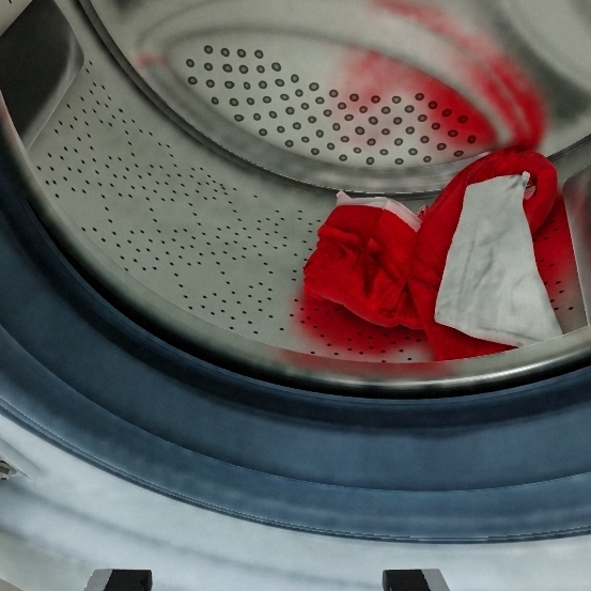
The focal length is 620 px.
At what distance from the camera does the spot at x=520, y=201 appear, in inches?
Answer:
About 18.2 in.
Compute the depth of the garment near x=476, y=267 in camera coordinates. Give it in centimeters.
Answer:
About 45.6 cm.
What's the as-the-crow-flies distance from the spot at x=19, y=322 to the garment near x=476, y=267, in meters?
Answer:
About 0.315 m.
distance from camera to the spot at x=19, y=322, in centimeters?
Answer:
About 26.6 cm.
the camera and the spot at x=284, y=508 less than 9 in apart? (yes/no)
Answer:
No.
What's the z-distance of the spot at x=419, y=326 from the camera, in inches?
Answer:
About 19.8 in.
